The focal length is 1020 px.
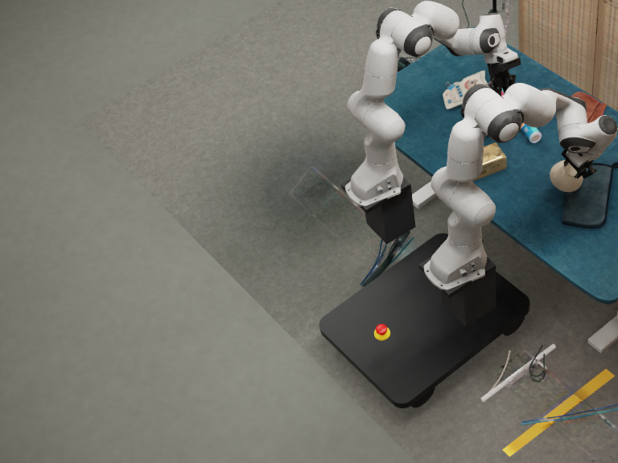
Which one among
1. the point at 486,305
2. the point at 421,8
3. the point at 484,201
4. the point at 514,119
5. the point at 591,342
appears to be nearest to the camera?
the point at 514,119

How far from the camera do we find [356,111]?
3605mm

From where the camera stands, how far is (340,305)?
162.16 inches

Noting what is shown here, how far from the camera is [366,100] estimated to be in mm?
3551

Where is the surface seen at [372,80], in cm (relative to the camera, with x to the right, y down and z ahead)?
(21.5, -51.2, 346.6)

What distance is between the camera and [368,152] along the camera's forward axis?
370.1cm

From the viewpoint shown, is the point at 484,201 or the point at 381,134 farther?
the point at 381,134

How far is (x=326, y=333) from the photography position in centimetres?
404.3

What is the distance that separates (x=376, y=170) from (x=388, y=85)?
387 mm

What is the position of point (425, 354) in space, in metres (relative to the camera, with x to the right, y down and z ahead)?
(0.445, 0.470, 3.909)

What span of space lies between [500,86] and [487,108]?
797 millimetres

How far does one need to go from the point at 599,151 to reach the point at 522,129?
0.576 m

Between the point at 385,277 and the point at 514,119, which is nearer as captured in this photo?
the point at 514,119

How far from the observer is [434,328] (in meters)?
3.978

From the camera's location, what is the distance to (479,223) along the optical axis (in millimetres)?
3235

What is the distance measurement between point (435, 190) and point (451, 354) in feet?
2.725

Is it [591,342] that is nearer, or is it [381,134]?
[381,134]

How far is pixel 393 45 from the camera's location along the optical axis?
134.52 inches

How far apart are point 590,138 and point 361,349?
48.65 inches

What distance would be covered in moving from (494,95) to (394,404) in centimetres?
131.2

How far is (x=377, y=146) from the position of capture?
11.947 ft

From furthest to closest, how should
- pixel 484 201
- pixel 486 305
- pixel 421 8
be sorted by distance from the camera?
pixel 486 305 > pixel 421 8 > pixel 484 201

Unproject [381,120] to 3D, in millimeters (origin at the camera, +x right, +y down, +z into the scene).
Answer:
(252, -386, 3530)
